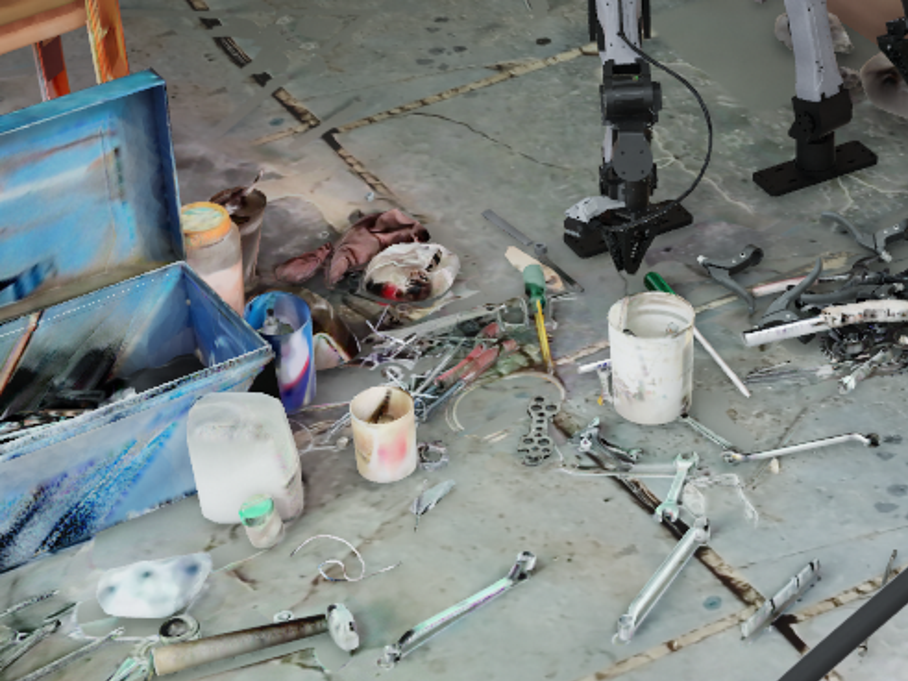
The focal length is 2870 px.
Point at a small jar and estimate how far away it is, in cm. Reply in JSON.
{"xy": [254, 517], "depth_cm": 382.4}
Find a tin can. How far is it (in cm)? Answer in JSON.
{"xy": [650, 391], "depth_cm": 401.4}
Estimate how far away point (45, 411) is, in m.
4.077
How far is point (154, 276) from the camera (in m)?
4.109
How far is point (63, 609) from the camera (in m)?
3.778
